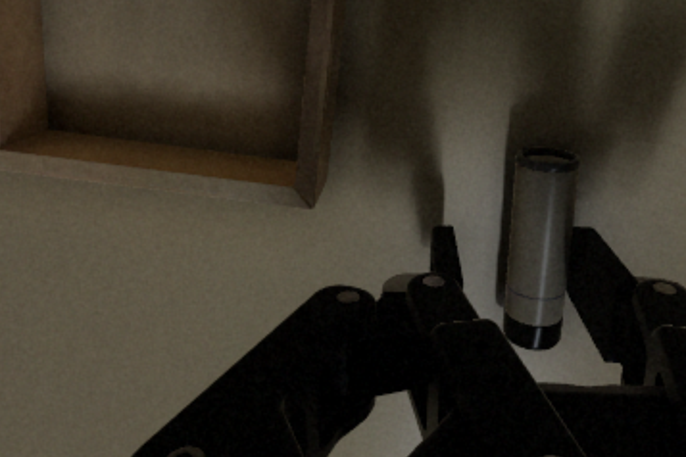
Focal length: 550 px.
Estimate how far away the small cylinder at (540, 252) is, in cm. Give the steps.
Real size ≈ 6.1 cm
Opposite edges: (533, 349), (548, 148)
Apparent size = √((548 - 533)² + (349 - 148)²) = 202 px
Distance from the camera = focal length × real size / apparent size = 550 × 6.1 / 202 = 16.6 cm
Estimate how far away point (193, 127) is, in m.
0.166
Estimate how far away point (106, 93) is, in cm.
16.4
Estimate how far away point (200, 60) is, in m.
0.161
